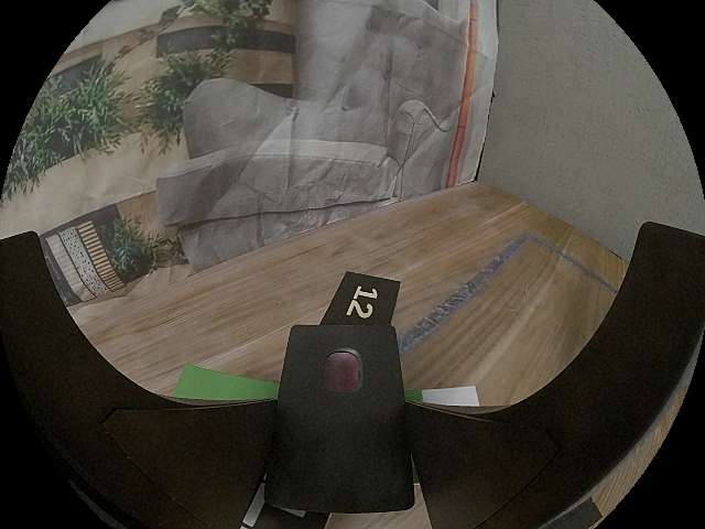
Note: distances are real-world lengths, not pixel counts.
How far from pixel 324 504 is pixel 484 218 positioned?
0.544 meters

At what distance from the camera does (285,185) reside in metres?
0.363

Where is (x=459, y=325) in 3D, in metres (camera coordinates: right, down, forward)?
(0.124, 0.071, 0.260)

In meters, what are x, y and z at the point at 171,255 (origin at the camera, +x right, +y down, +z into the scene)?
(-0.259, -0.013, 0.287)

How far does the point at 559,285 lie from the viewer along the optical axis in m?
0.305

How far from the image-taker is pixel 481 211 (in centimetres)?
50.8

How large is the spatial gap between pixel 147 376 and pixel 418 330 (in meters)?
0.316

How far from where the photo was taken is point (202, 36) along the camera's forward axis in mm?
152

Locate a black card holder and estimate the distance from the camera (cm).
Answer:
(354, 382), 11.2 cm

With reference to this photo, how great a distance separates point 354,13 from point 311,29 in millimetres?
74

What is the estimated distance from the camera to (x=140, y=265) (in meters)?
0.260

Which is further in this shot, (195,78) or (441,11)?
(441,11)

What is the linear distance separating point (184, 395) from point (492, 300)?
34.5 cm

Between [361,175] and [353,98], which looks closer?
[353,98]

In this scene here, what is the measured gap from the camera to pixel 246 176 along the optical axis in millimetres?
331

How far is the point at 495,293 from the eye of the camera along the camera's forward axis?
299 mm

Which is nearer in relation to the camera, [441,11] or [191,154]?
[191,154]

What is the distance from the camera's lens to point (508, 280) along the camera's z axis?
320 millimetres
